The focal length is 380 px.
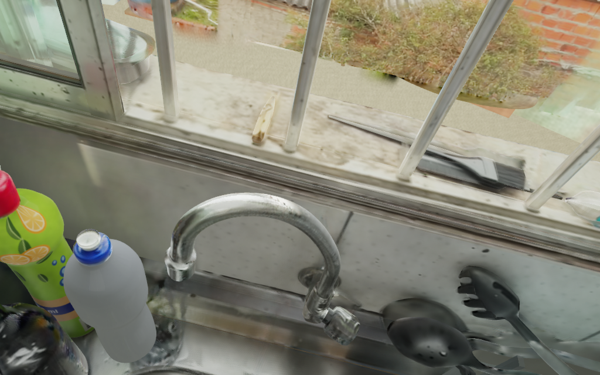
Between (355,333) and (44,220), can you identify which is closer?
(44,220)

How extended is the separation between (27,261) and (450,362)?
424 millimetres

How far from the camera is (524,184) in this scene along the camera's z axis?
0.40 m

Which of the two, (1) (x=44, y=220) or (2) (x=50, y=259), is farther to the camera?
(2) (x=50, y=259)

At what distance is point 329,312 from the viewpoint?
0.43 meters

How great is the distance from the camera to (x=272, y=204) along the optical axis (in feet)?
0.81

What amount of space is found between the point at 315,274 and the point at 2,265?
33.4 cm

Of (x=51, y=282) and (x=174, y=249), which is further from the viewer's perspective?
(x=51, y=282)

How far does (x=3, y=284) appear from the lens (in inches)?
15.90

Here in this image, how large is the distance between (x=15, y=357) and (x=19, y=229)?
0.11 metres

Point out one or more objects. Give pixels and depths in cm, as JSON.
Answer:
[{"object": "tap knob", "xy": [345, 330], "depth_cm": 42.0}, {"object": "grey soap bottle", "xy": [122, 303], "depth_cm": 34.1}, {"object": "dark grey brush", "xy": [493, 168], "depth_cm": 41.4}, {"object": "black pasta server", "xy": [506, 308], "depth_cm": 38.8}, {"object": "black ladle", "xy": [423, 340], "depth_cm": 40.0}, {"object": "chrome tap spout", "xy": [267, 207], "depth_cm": 24.6}]

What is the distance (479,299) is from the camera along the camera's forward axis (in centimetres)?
39.3

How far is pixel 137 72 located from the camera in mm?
405

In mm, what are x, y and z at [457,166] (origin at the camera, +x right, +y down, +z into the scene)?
(171, -23, 411)

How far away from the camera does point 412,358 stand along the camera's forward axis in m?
0.41

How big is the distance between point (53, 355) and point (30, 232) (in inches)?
4.88

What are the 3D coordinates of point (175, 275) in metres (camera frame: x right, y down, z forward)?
(-0.090, 0.063, 0.272)

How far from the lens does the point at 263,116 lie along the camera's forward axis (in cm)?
39.7
